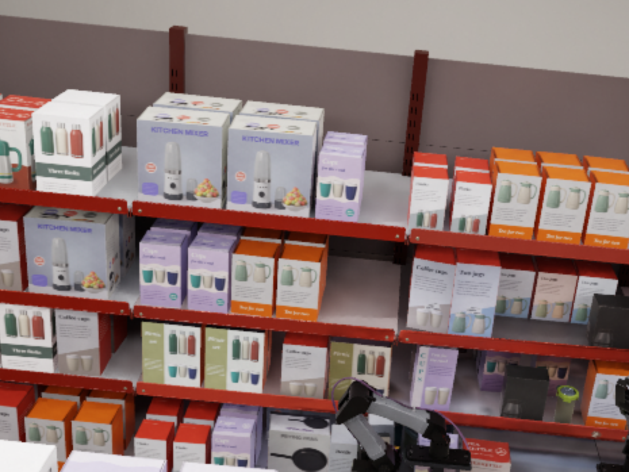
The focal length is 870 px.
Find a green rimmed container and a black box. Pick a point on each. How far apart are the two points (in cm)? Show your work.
Green rimmed container: at (566, 410), depth ≈ 298.0 cm
Black box: at (516, 395), depth ≈ 297.6 cm
Offset in the image plane ≈ 18.0 cm
Depth offset = 298.0 - 297.6 = 0.4 cm
Total distance = sqrt(offset in the image plane^2 + depth offset^2) = sqrt(18.0^2 + 0.4^2) = 18.0 cm
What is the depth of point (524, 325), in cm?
300.3
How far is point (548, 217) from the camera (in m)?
2.731
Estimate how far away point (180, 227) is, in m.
2.940
